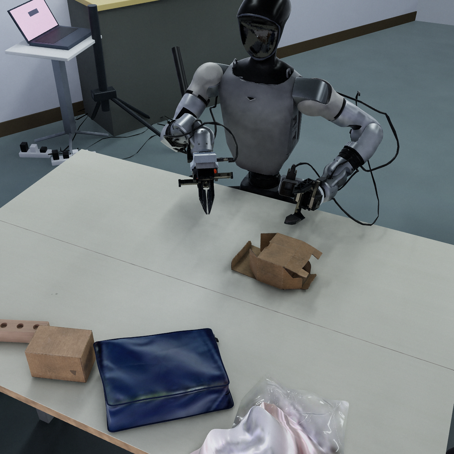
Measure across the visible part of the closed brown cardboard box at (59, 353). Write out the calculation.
Physical size ≈ 9.3 cm
Endpoints: (57, 379), (63, 327)
Apparent size = √((63 − 57)² + (379 − 327)²) = 52 px
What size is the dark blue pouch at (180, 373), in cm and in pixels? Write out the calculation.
Physical size ≈ 20.9 cm
Endpoints: (103, 387), (224, 366)
Apparent size = √((224 − 103)² + (387 − 366)²) = 123 px
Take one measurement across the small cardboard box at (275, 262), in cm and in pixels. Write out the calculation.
Physical size ≈ 12.0 cm
Endpoints: (268, 284), (286, 235)
Apparent size = √((286 − 268)² + (284 − 235)²) = 52 px
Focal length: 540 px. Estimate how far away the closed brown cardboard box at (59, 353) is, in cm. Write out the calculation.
Distance from the camera = focal length × physical size / apparent size = 540 × 9.3 / 52 = 96.6 cm
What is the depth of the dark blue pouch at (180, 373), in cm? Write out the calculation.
Distance from the camera = focal length × physical size / apparent size = 540 × 20.9 / 123 = 91.8 cm
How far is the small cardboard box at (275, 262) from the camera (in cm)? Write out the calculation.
Distance from the camera = focal length × physical size / apparent size = 540 × 12.0 / 52 = 124.6 cm
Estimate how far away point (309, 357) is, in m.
1.04
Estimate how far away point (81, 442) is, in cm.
173.3
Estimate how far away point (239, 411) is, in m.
0.94
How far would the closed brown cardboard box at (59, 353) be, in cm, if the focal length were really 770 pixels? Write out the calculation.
Distance from the camera = focal length × physical size / apparent size = 770 × 9.3 / 52 = 137.7 cm
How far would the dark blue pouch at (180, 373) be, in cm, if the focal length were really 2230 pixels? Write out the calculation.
Distance from the camera = focal length × physical size / apparent size = 2230 × 20.9 / 123 = 378.9 cm
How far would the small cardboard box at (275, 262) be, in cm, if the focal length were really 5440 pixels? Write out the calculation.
Distance from the camera = focal length × physical size / apparent size = 5440 × 12.0 / 52 = 1255.4 cm
